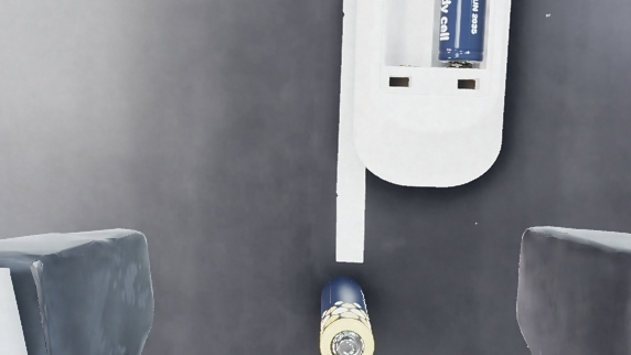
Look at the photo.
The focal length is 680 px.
Quick check: how far is point (297, 160) from the battery at pixel (350, 313)? Tell me briefly. Roughly 6.1 cm in a straight line.
Quick one: depth of the battery at pixel (350, 313)? Tell me briefly. Around 18.8 cm.
Depth to point (423, 40), please. Tell me briefly. Around 21.6 cm.
Along the viewing direction, how far away is point (504, 250)? Answer in a sentence. It's 23.0 cm away.
Depth check: which is nearer the camera, point (77, 289) or point (10, 10)? Answer in a sentence. Point (77, 289) sits closer.
At what distance from the camera does point (328, 79) appear? Tell me briefly. About 22.5 cm.
What distance is point (297, 160) from the camera at? Tell me briefly. Maybe 22.8 cm.
